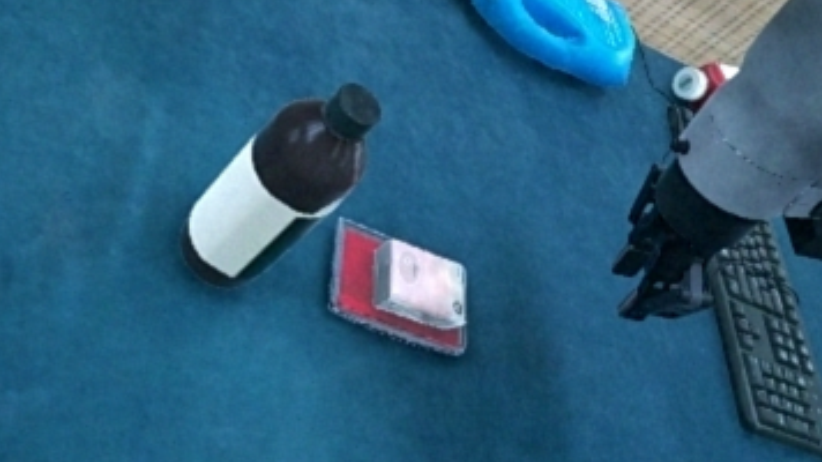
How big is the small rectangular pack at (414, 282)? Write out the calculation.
Real size ≈ 7.8 cm
Opposite edges: (374, 270), (464, 298)
Apparent size = √((464 − 374)² + (298 − 270)²) = 94 px
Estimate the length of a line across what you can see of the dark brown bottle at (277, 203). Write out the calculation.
Real size ≈ 6.6 cm
Opposite edges: (233, 159), (306, 232)
Apparent size = √((306 − 233)² + (232 − 159)²) = 103 px
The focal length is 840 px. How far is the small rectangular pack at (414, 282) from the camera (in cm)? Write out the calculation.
Depth = focal length × real size / apparent size = 840 × 7.8 / 94 = 69.7 cm
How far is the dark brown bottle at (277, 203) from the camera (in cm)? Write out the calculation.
Depth = focal length × real size / apparent size = 840 × 6.6 / 103 = 53.8 cm
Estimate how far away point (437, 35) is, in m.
0.92
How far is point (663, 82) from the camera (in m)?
1.16
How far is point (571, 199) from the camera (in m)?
0.90
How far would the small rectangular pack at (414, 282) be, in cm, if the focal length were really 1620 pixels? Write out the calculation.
Depth = focal length × real size / apparent size = 1620 × 7.8 / 94 = 134.4 cm
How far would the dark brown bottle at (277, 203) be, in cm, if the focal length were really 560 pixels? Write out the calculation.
Depth = focal length × real size / apparent size = 560 × 6.6 / 103 = 35.9 cm
